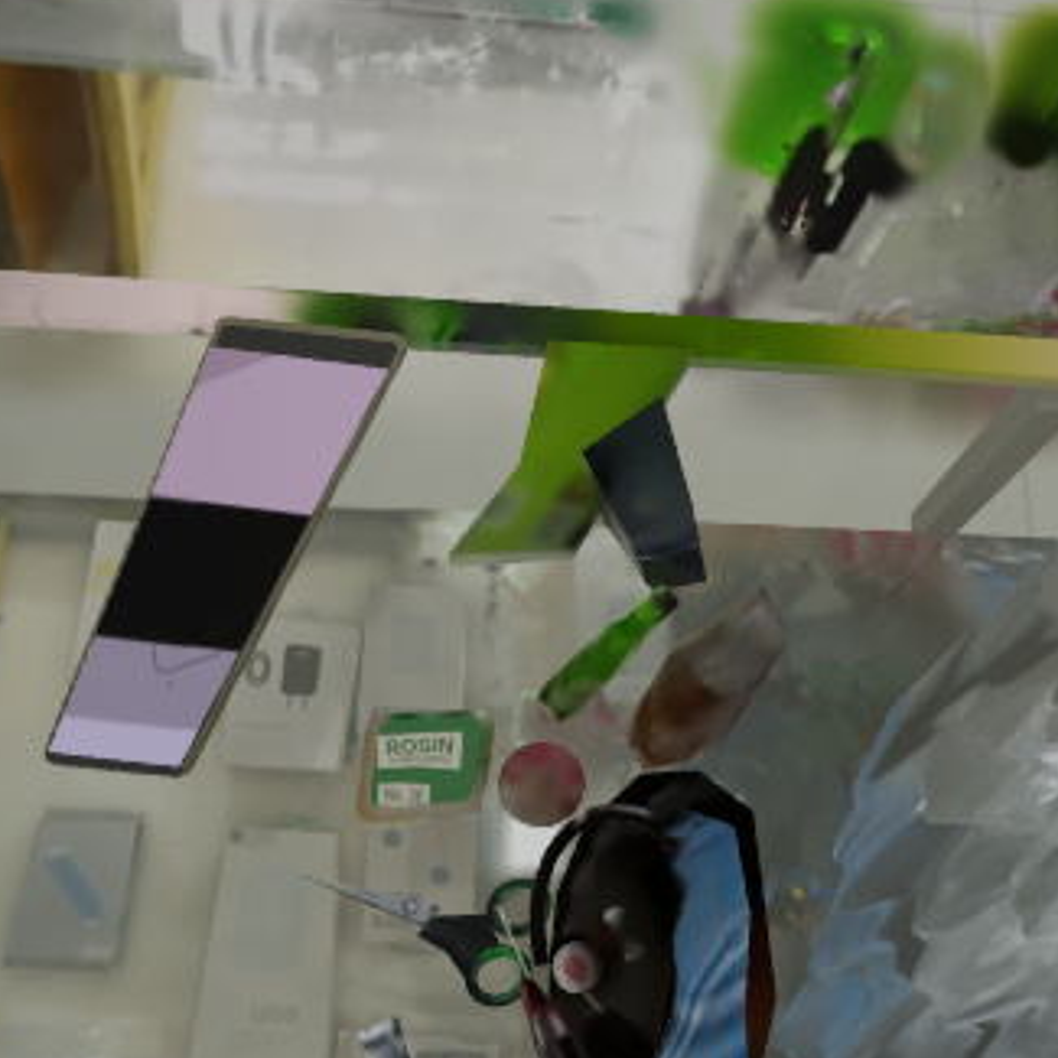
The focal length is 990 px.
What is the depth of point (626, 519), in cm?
48.7
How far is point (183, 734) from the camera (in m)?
0.527
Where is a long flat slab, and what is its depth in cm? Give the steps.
Position in the image: (294, 382)
Opposite edges: (90, 768), (318, 325)
Size in pixels = sqrt((318 - 90)^2 + (768 - 325)^2) = 498 px
True size ≈ 28.4 cm
Distance = focal length * true size / size in pixels = 990 * 28.4 / 498 = 56.5 cm
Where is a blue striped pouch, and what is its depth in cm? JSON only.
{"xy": [668, 848], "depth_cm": 50.2}
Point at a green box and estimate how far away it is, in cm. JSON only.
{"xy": [512, 532], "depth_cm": 56.5}
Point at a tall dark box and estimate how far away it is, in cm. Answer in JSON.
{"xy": [620, 483], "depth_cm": 49.2}
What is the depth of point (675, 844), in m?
0.502
